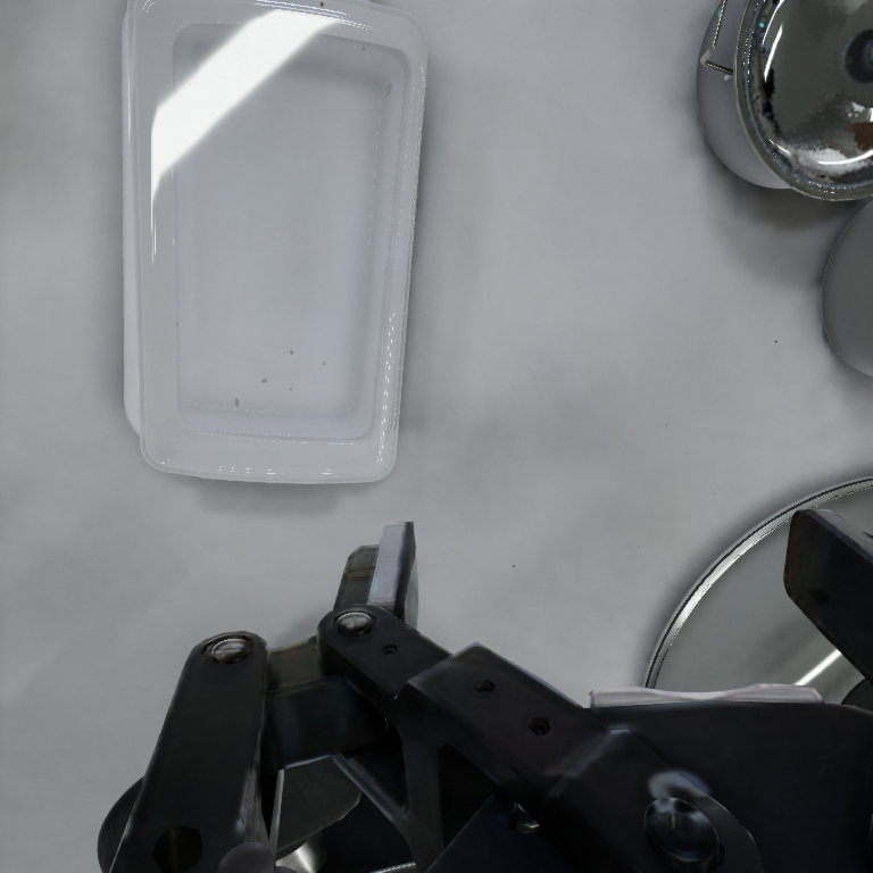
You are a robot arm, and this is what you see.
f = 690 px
Prompt: In this wrist-cam shot, is the box at pixel (x=249, y=309) on the left or the right side of the fingers?
Response: Left.

Prompt: Tell me whether the jaws would still fall short of the small short pot at pixel (x=737, y=155) once pushed 20 centimetres along their axis.
Response: No.

Prompt: Are my fingertips within 9 centimetres of pixel (x=620, y=614)?
Response: No.

Prompt: The gripper should point straight at the small short pot at pixel (x=737, y=155). How far must it move in each in-plane direction?
Response: Right: 8.1 centimetres; up: 9.4 centimetres.

Prompt: left/right + up/down from the gripper's centerline to pixel (x=108, y=759)
Response: Left: 19.2 centimetres; down: 17.1 centimetres.

Prompt: Is the box at pixel (x=249, y=309) higher or lower than the gripper's aim point in the wrist camera, and by what distance?
Response: Up: 4.7 centimetres.

Prompt: from the fingertips, is pixel (x=429, y=372) under 8 centimetres away
Response: No.

